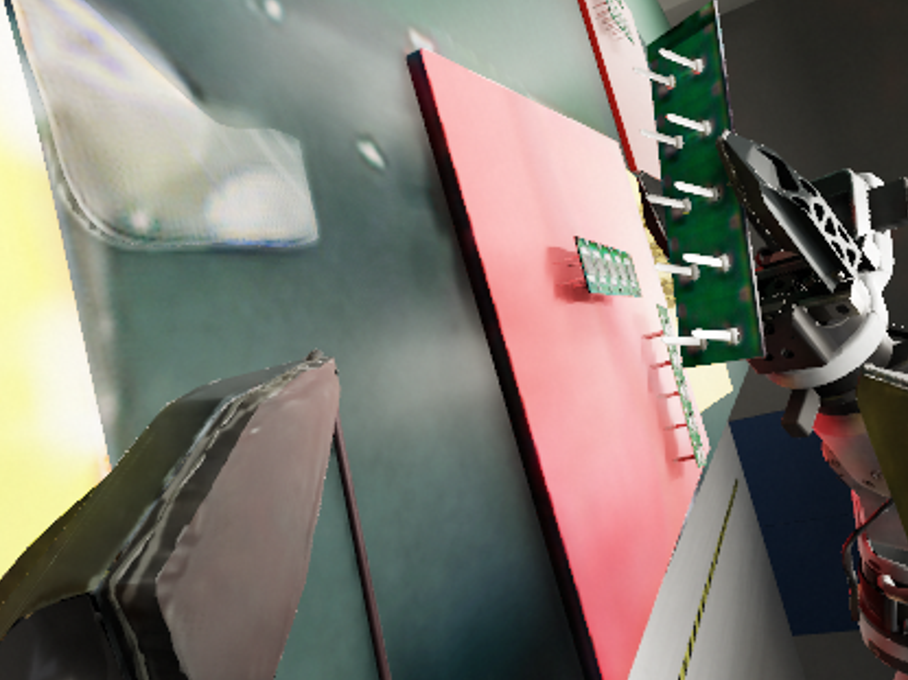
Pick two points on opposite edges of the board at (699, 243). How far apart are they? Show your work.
Actual size ≈ 15.3 cm
Edges: (669, 30), (716, 362)
Size in the image = √((716 - 669)² + (362 - 30)²) = 335 px
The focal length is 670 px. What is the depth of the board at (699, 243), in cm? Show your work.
Depth = focal length × actual size / size in the image = 670 × 15.3 / 335 = 30.6 cm
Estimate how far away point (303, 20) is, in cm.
29.8
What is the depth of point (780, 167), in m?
0.27
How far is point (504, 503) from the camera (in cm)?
33.6
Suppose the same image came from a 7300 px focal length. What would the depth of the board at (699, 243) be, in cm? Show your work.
Depth = focal length × actual size / size in the image = 7300 × 15.3 / 335 = 333.4 cm
